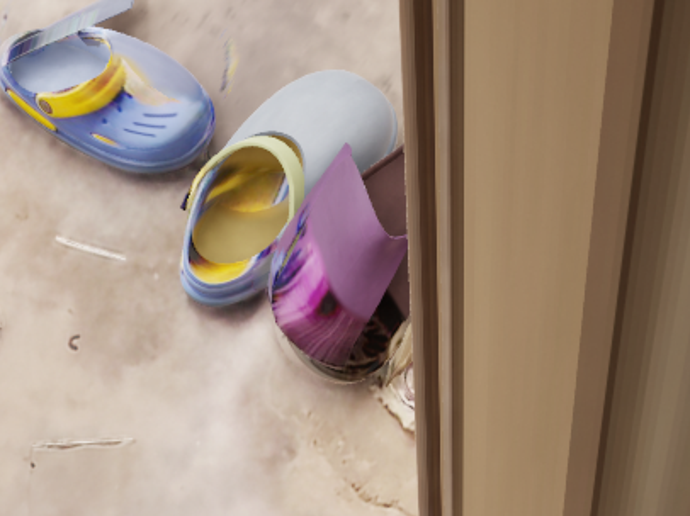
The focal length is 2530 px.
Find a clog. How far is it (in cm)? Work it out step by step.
Position in the image: (294, 134)
Edges: (182, 283), (369, 81)
Size in pixels = sqrt((369 - 182)**2 + (283 - 81)**2) = 275 px
True size ~ 25.1 cm
Depth = focal length * true size / size in pixels = 2530 * 25.1 / 275 = 230.9 cm
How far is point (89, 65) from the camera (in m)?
2.340
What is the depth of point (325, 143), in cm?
221.5
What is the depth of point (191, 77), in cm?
229.0
